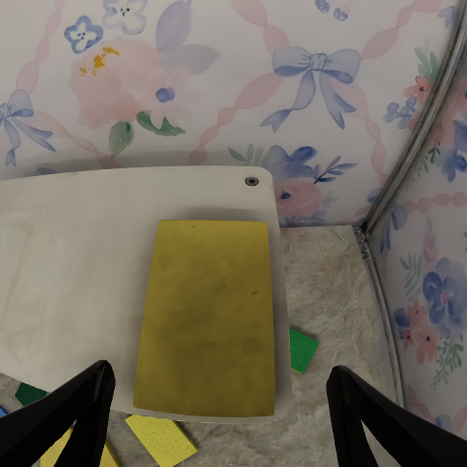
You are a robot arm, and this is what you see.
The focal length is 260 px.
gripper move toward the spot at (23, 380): left: 13 centimetres / down: 5 centimetres / forward: 1 centimetre
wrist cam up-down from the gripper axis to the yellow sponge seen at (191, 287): up: 1 centimetre
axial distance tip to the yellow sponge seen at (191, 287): 6 centimetres
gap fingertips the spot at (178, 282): 6 centimetres
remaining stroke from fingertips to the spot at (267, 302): 5 centimetres
